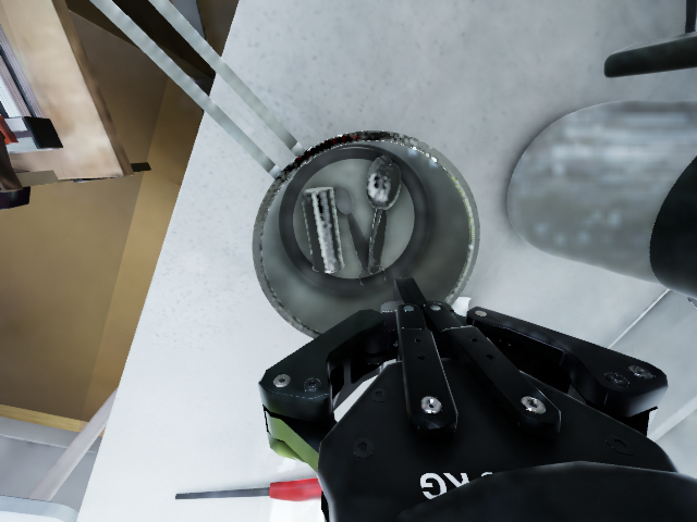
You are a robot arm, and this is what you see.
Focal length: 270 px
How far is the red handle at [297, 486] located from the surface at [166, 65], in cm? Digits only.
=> 57
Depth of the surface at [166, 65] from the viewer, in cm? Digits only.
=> 14
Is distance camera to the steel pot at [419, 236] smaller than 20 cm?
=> no
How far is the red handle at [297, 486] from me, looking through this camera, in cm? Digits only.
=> 45
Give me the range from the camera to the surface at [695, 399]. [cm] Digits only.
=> 33
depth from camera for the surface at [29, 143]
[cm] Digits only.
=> 35
